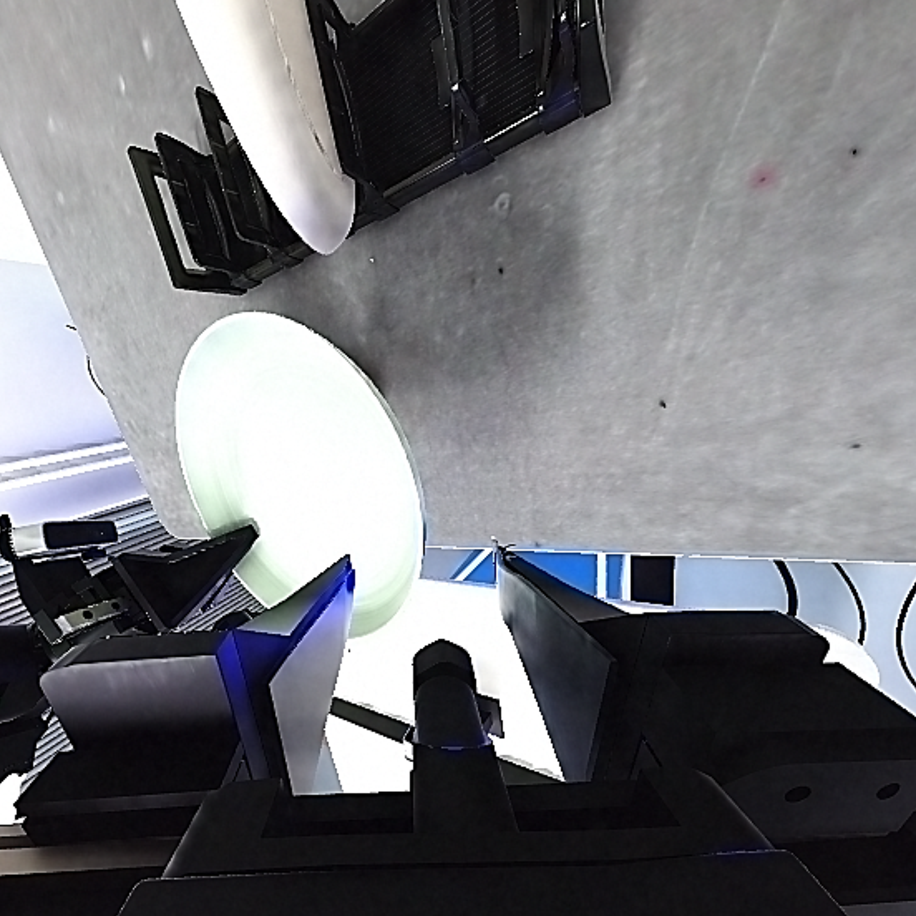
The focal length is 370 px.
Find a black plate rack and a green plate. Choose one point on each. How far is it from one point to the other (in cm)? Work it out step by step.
Black plate rack: at (523, 58), depth ≈ 24.1 cm
Green plate: at (277, 473), depth ≈ 24.6 cm
Gap across the image ≈ 31.4 cm
Depth gap = 24.6 − 24.1 = 0.5 cm
Distance = √(gap across the image² + depth gap²) = √(31.4² + 0.5²) = 31.4 cm
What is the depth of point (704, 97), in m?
0.216
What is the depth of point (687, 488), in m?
0.288
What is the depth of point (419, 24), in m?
0.262
